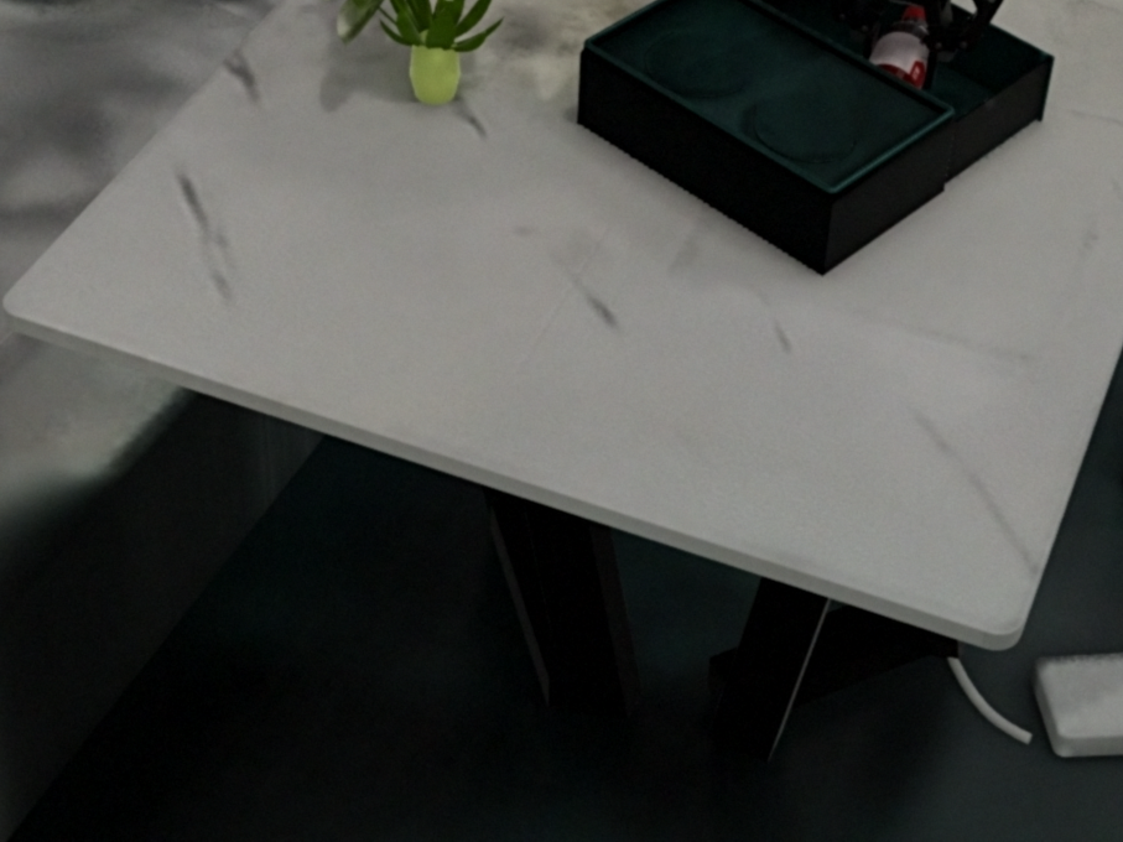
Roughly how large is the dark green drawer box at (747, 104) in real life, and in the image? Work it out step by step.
True size ~ 26.4 cm
Endpoints: (615, 22), (916, 210)
Apparent size = sqrt((916 - 615)**2 + (210 - 22)**2) = 355 px
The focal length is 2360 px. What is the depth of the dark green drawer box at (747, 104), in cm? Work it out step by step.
Depth = focal length * true size / apparent size = 2360 * 26.4 / 355 = 175.5 cm
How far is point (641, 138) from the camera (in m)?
1.733
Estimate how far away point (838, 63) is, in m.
1.740
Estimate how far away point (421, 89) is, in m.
1.783
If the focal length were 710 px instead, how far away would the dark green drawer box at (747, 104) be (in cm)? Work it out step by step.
Depth = focal length * true size / apparent size = 710 * 26.4 / 355 = 52.8 cm
